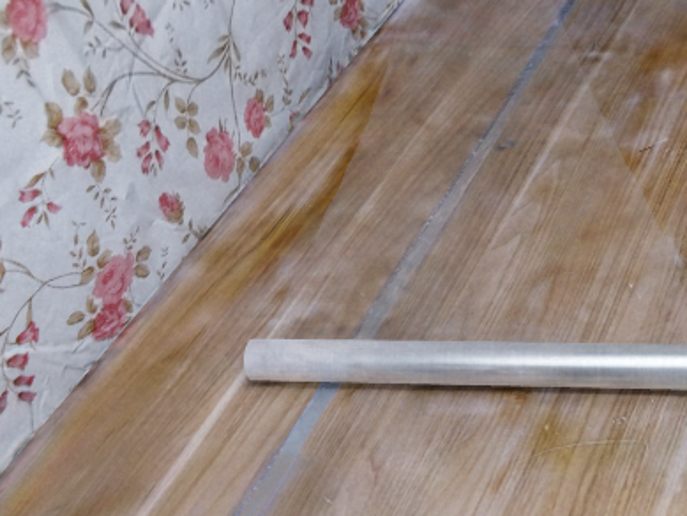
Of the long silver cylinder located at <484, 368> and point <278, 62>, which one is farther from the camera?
point <278, 62>

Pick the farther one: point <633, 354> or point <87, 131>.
point <87, 131>

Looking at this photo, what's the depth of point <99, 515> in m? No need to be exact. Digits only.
0.89

